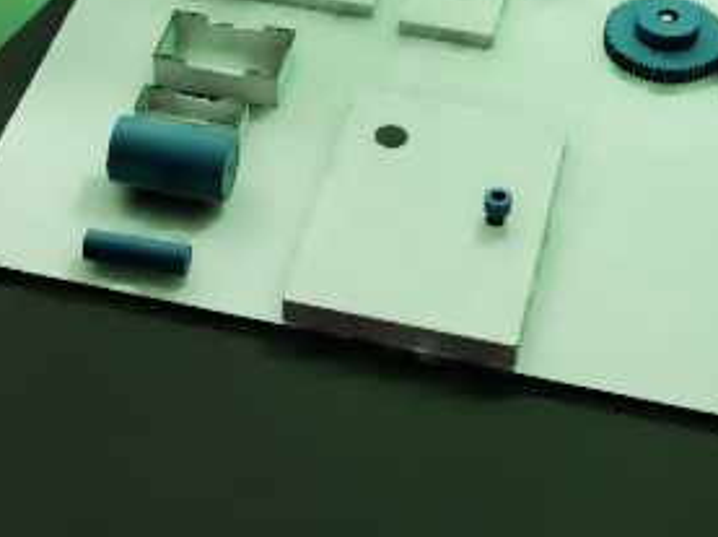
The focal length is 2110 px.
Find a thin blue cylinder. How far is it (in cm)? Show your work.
Location: (125, 245)
Edges: (83, 243), (191, 261)
Size in pixels = √((191 − 83)² + (261 − 243)²) = 109 px
Actual size ≈ 5.1 cm
Distance = focal length × actual size / size in pixels = 2110 × 5.1 / 109 = 98.7 cm
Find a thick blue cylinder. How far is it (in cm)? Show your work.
Location: (167, 146)
Edges: (108, 147), (237, 169)
Size in pixels = √((237 − 108)² + (169 − 147)²) = 131 px
Actual size ≈ 6.2 cm
Distance = focal length × actual size / size in pixels = 2110 × 6.2 / 131 = 99.9 cm
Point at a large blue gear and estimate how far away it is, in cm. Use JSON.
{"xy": [677, 47], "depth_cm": 107.1}
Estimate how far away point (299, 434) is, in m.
0.906
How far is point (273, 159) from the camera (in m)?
1.035
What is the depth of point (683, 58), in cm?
106.9
